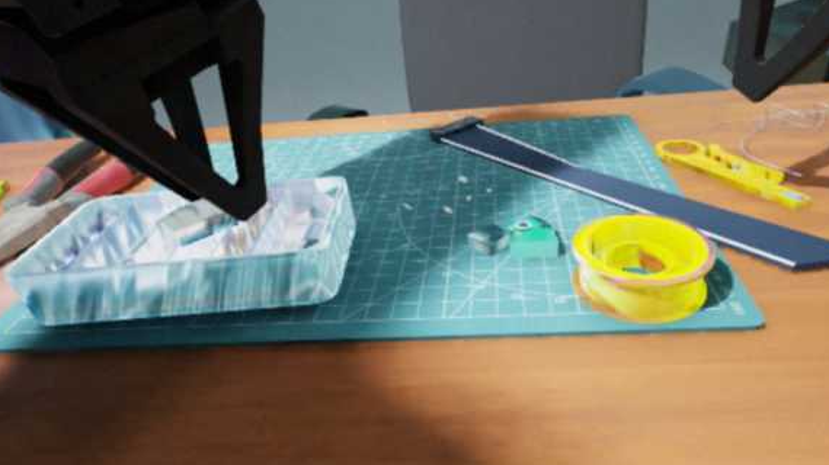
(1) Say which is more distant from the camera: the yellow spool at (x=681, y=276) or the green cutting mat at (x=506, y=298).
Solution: The more distant is the green cutting mat.
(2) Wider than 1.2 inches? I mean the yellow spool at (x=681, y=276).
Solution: Yes.
